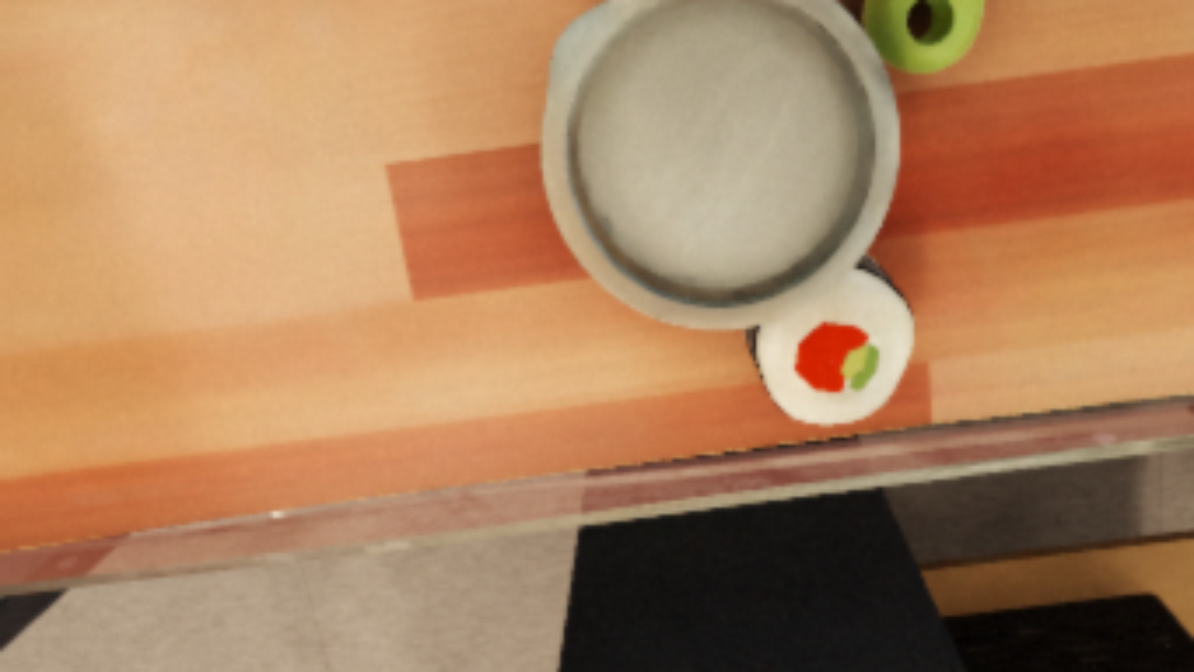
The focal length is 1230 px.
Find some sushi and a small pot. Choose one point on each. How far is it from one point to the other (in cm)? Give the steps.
Sushi: pixel (838, 362), depth ≈ 25.0 cm
Small pot: pixel (712, 85), depth ≈ 23.5 cm
Gap in the image plane ≈ 5.8 cm
Depth gap = 25.0 − 23.5 = 1.5 cm
Straight-line distance = √(gap in the image plane² + depth gap²) = √(5.8² + 1.5²) = 6.0 cm
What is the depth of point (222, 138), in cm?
26.3
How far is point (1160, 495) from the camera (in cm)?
86.2
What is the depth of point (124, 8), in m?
0.254
